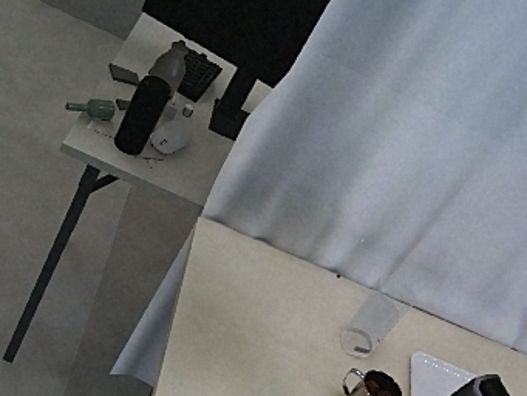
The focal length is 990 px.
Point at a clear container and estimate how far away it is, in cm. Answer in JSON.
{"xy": [396, 290], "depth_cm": 192.1}
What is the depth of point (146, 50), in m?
2.336
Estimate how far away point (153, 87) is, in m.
1.947
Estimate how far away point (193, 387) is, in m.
1.688
